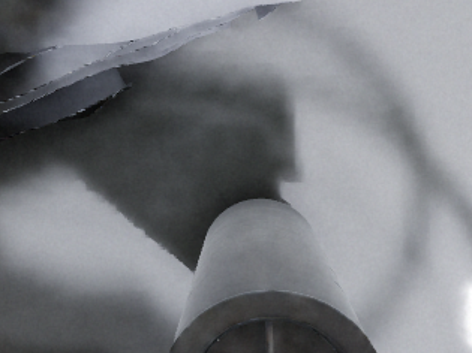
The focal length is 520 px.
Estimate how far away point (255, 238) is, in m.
0.128
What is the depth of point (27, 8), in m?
0.128
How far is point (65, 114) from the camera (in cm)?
16.0
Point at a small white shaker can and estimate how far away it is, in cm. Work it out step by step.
Position in the image: (276, 349)
Edges: (177, 329), (362, 329)
Span in pixels = 362 - 177 = 185 px
Actual span ~ 3.4 cm
Distance from the camera = focal length * actual span / span in pixels = 520 * 3.4 / 185 = 9.6 cm
